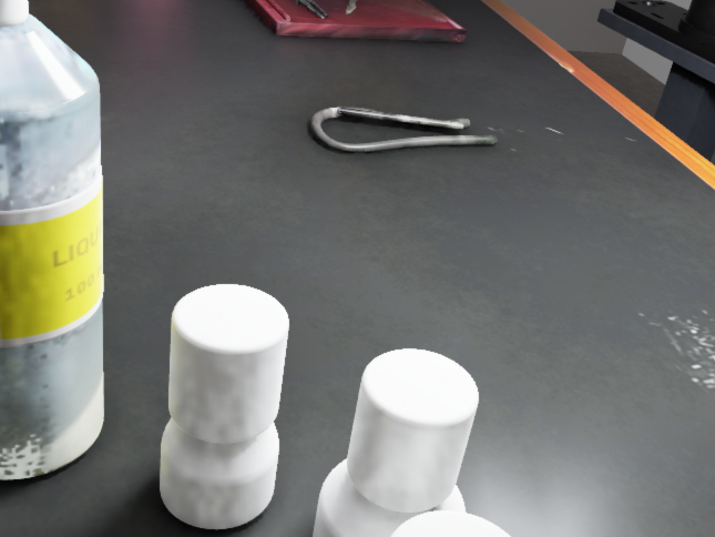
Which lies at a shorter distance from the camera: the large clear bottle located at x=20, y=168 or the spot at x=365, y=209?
The nearer one is the large clear bottle located at x=20, y=168.
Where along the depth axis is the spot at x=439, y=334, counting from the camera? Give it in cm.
Around 33.8 cm.
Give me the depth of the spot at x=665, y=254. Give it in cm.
It's about 41.9 cm away.
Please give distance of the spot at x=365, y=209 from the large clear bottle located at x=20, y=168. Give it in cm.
It's about 22.7 cm.
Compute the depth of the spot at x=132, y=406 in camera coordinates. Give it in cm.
It's roughly 28.2 cm from the lens.
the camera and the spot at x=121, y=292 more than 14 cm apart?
Yes
